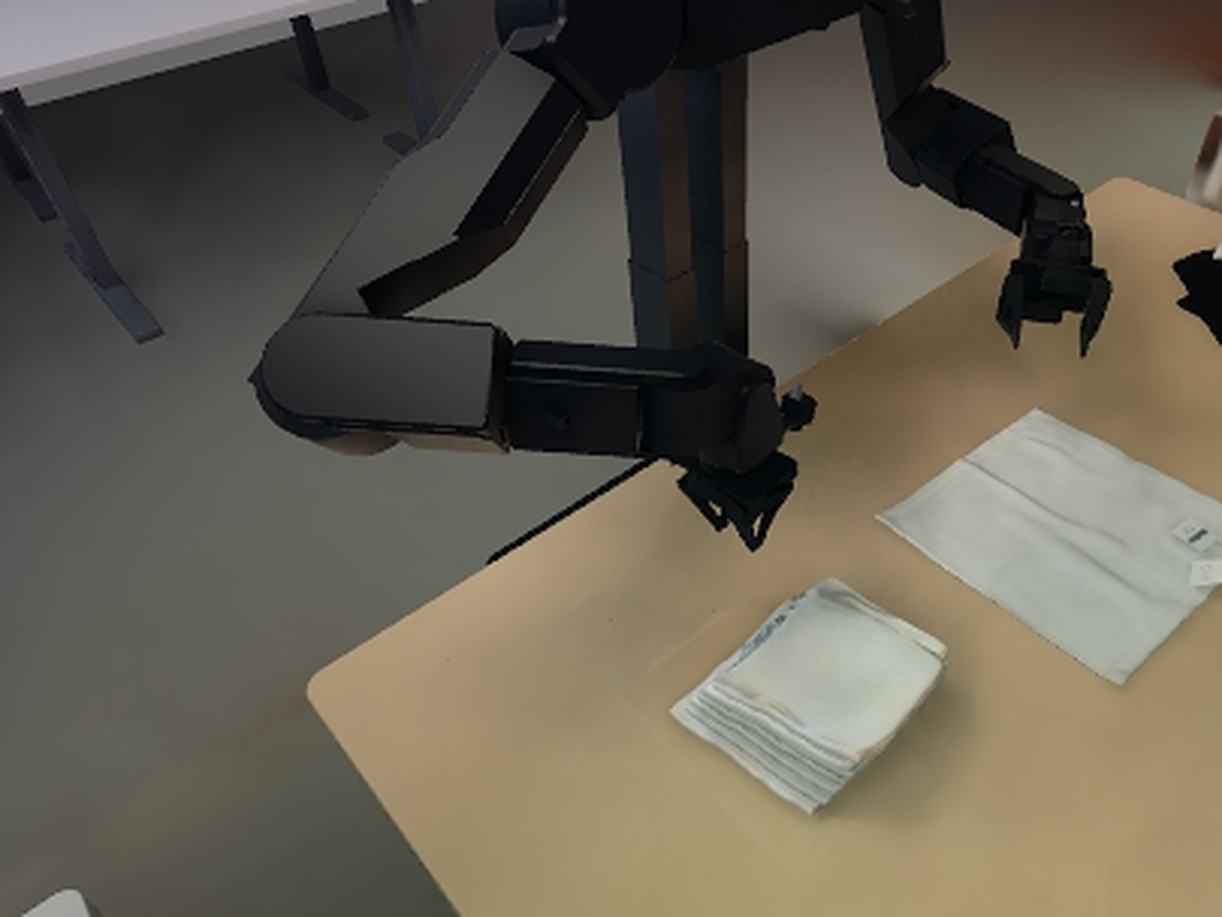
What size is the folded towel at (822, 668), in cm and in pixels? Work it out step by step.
True size ≈ 14.8 cm
Edge pixels: (769, 638), (907, 717)
Apparent size = √((907 - 769)² + (717 - 638)²) = 159 px
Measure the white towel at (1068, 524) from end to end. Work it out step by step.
True size ≈ 29.9 cm
Edge pixels: (969, 454), (1193, 612)
Apparent size = √((1193 - 969)² + (612 - 454)²) = 274 px
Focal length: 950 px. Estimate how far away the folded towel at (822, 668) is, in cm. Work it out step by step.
Distance = focal length · true size / apparent size = 950 · 14.8 / 159 = 88.4 cm
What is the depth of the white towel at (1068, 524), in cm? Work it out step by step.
Distance = focal length · true size / apparent size = 950 · 29.9 / 274 = 103.7 cm
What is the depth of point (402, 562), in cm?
199.3
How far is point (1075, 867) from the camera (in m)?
0.792
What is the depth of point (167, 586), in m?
1.949
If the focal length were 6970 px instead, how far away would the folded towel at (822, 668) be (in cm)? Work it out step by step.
Distance = focal length · true size / apparent size = 6970 · 14.8 / 159 = 648.8 cm
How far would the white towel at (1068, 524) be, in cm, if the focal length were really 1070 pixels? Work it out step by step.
Distance = focal length · true size / apparent size = 1070 · 29.9 / 274 = 116.8 cm
